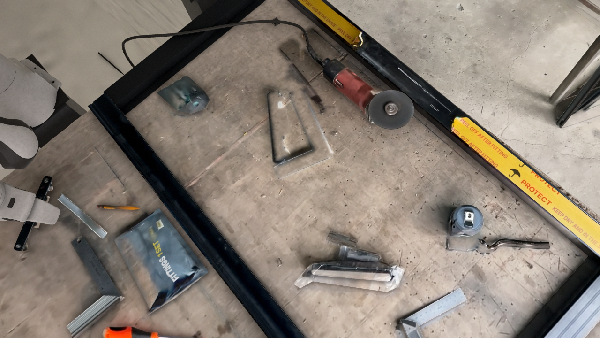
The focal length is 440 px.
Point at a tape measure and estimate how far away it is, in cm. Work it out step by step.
Location: (468, 218)
Edges: (450, 219), (484, 220)
Apparent size = √((484 - 450)² + (220 - 219)²) = 34 px
Physical size ≈ 6.9 cm
Distance = focal length × physical size / apparent size = 440 × 6.9 / 34 = 89.3 cm
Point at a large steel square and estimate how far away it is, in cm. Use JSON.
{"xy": [101, 276], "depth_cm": 101.7}
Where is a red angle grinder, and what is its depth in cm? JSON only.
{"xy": [375, 102], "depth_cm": 102.0}
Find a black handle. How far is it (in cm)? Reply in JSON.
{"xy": [21, 246], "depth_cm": 104.3}
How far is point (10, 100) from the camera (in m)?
1.09
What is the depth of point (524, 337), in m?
0.88
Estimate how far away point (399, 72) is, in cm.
108.6
